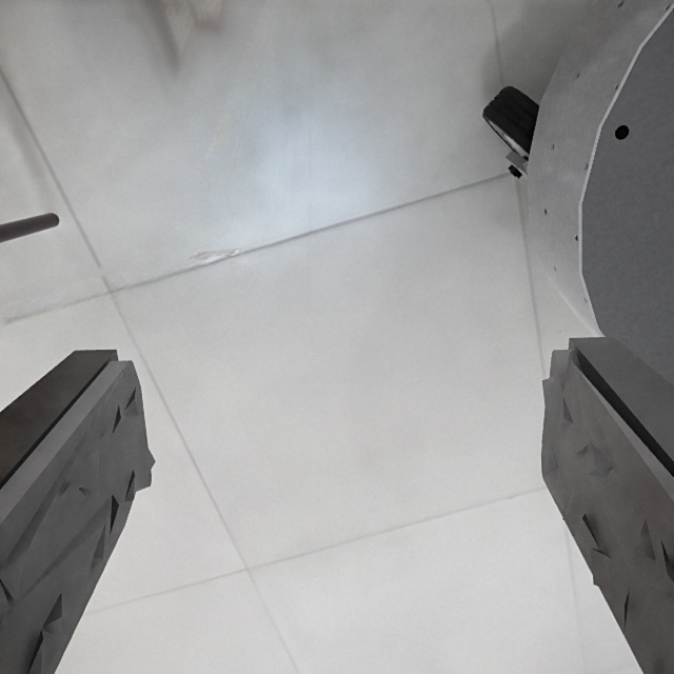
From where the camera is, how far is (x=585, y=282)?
2.089ft

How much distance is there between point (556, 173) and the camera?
2.124 ft

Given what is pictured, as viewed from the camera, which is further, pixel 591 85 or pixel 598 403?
pixel 591 85

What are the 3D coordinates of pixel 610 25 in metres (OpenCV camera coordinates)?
(0.248, -0.282, 0.600)

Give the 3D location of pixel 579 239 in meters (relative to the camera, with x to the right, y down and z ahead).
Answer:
(0.226, -0.091, 0.615)

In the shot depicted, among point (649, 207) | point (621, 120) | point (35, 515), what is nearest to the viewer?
point (35, 515)

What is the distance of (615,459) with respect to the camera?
0.050 m

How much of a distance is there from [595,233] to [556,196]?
61 millimetres

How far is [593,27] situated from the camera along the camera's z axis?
2.058 ft

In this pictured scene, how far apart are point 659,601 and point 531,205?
73.6cm

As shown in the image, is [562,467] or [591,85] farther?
[591,85]

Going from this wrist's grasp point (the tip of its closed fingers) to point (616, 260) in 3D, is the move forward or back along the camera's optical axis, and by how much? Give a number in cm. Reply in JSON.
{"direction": "forward", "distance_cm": 55.9}

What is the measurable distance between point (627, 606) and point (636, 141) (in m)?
0.610

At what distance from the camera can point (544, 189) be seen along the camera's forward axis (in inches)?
26.74

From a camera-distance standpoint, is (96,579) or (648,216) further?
(648,216)

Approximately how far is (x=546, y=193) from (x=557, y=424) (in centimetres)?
66.3

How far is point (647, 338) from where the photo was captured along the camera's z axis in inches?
26.47

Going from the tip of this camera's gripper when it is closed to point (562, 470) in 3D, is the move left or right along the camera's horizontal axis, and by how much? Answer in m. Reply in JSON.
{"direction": "right", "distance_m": 0.021}

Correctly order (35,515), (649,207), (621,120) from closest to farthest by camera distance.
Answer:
1. (35,515)
2. (621,120)
3. (649,207)

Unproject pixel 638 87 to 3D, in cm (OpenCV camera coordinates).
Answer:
(25.3, -20.9, 55.4)

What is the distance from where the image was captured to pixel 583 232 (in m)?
0.612

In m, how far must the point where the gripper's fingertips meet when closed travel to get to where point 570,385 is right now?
0.023

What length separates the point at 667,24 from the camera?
0.533 meters

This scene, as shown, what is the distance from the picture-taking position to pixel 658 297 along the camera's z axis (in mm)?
651

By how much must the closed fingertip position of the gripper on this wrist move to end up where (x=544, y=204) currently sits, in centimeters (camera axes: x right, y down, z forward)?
(21.6, -14.6, 61.9)

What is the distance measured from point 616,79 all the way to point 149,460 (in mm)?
599

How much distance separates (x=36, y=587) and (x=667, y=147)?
645mm
